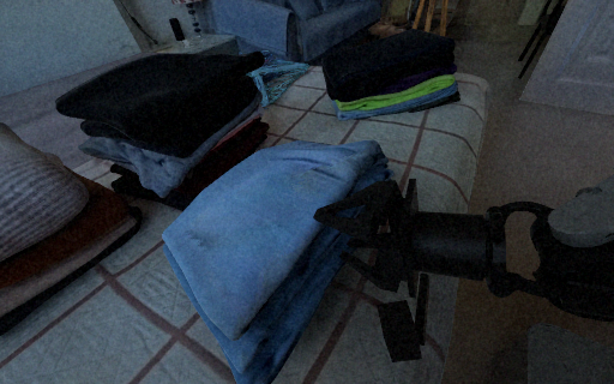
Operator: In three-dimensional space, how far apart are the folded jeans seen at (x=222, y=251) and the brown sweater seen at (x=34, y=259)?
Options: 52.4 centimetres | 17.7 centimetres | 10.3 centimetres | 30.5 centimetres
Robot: 30.5 centimetres
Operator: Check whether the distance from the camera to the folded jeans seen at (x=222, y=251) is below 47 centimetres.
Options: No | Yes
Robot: Yes
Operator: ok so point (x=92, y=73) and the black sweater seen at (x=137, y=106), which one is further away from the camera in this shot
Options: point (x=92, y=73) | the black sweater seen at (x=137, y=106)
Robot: point (x=92, y=73)
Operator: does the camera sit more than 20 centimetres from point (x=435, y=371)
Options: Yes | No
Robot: Yes
